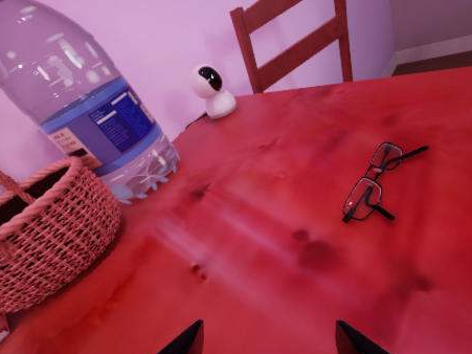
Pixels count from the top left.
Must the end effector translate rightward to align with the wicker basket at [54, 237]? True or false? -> False
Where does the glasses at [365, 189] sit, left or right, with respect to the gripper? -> Right
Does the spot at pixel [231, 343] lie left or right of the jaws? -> Left
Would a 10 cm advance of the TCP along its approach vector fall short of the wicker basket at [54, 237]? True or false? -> True
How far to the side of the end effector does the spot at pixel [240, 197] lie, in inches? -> 1.1 in left
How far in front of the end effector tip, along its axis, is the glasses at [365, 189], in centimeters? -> 18.0 cm
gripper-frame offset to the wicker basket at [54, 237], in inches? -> 10.8 in left, 1.9 in down, 9.9 in forward
